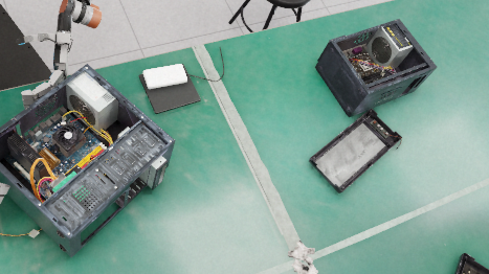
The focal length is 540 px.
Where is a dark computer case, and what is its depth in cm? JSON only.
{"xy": [44, 185], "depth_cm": 160.8}
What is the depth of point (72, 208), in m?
1.440
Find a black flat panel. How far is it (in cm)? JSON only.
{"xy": [177, 92], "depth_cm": 187.5}
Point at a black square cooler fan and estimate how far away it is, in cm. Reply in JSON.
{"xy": [64, 144], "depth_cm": 162.5}
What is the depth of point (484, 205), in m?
1.880
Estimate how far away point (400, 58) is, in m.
2.034
